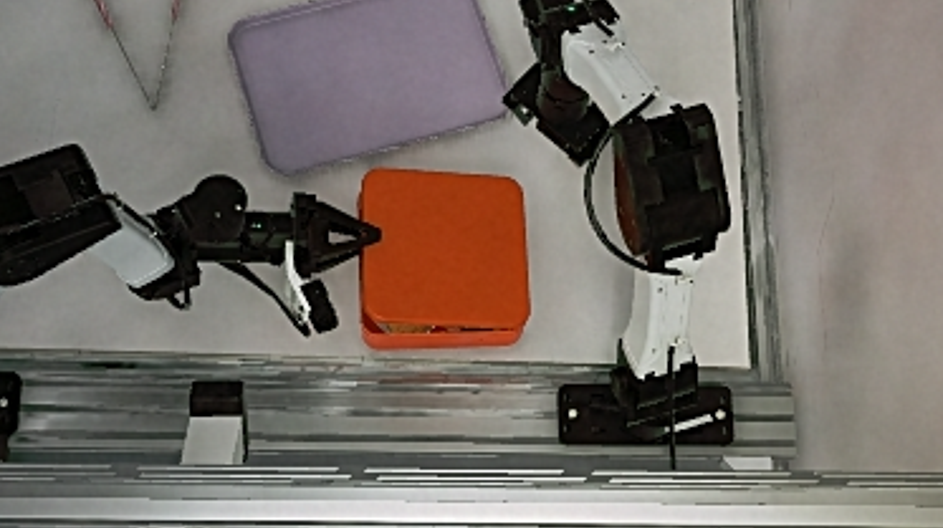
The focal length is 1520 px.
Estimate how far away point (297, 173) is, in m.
1.814
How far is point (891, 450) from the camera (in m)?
1.422
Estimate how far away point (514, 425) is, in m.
1.728
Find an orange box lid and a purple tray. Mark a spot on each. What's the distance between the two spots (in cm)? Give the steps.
Orange box lid: at (453, 228), depth ≈ 173.7 cm
Purple tray: at (393, 82), depth ≈ 187.2 cm
Offset in the image plane ≈ 20.1 cm
Depth offset = 187.2 − 173.7 = 13.5 cm
Distance = √(offset in the image plane² + depth offset²) = √(20.1² + 13.5²) = 24.2 cm
